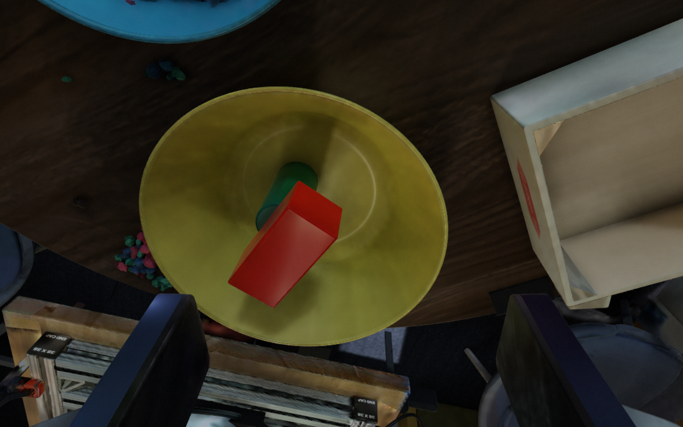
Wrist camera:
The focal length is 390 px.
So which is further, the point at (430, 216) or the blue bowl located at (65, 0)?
the point at (430, 216)
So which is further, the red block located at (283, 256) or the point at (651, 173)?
the point at (651, 173)
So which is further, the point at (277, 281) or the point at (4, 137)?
the point at (4, 137)
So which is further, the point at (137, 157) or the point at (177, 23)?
the point at (137, 157)
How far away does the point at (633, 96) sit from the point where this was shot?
roughly 22.8 cm
